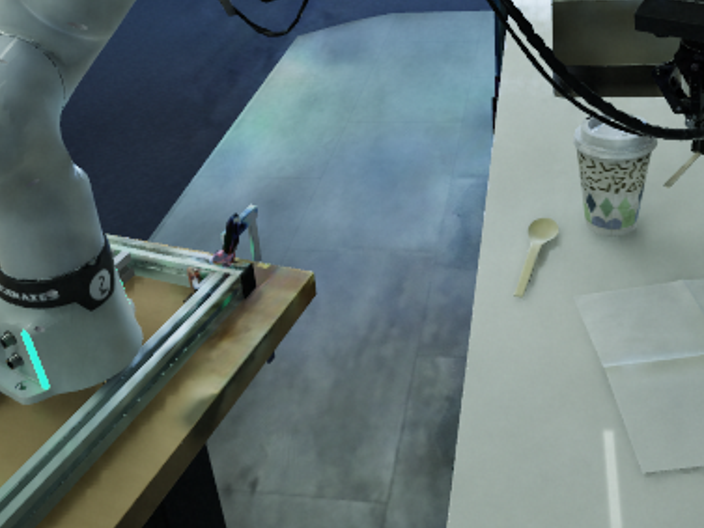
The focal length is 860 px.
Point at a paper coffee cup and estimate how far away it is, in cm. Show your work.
Location: (604, 211)
Endpoints: (582, 192), (641, 195)
Apparent size = √((641 − 582)² + (195 − 192)²) = 59 px
Physical size ≈ 6.5 cm
Depth = focal length × physical size ÷ apparent size = 860 × 6.5 ÷ 59 = 94.7 cm
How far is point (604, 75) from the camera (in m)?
1.855
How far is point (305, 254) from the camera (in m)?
2.598
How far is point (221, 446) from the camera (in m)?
1.933
